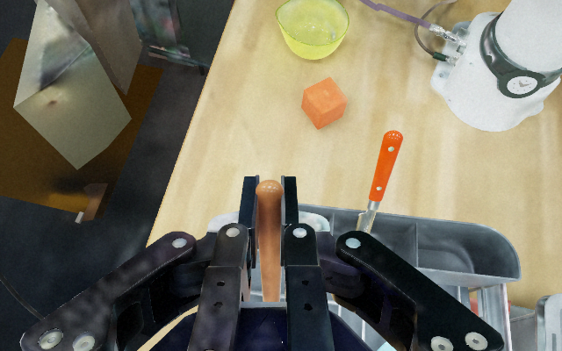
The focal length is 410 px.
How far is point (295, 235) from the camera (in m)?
0.147
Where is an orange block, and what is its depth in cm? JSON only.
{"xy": [321, 99], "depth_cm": 62.7}
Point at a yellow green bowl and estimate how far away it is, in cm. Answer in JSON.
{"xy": [311, 34], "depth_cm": 74.0}
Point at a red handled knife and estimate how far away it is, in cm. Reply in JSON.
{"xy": [396, 139], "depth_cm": 37.7}
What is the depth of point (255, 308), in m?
0.123
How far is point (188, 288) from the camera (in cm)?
14.6
